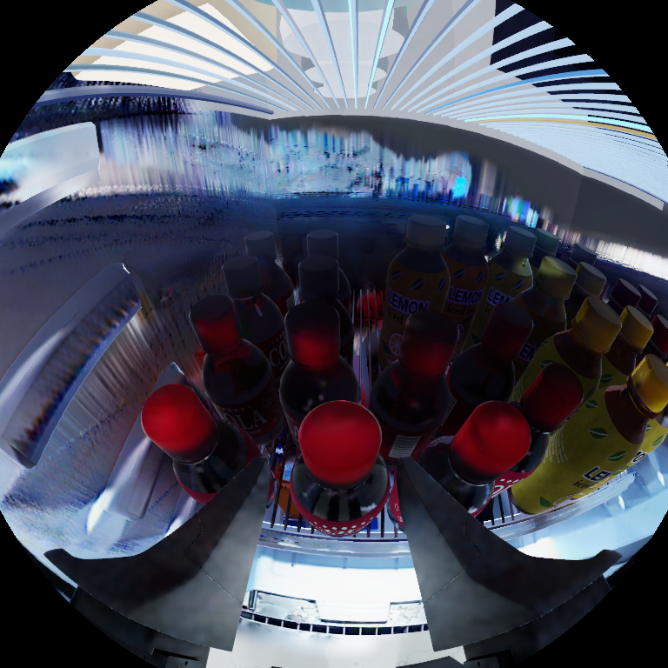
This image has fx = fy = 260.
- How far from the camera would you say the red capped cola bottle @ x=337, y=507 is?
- 9.1 centimeters
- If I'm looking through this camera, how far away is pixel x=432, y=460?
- 10.3 centimeters
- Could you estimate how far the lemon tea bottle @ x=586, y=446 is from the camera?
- 8.5 centimeters
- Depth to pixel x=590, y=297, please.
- 9.6 centimeters
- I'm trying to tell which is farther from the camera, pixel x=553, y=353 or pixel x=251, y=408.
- Pixel x=251, y=408
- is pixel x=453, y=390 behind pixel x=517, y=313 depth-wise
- Yes
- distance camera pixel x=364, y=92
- 15.0 centimeters
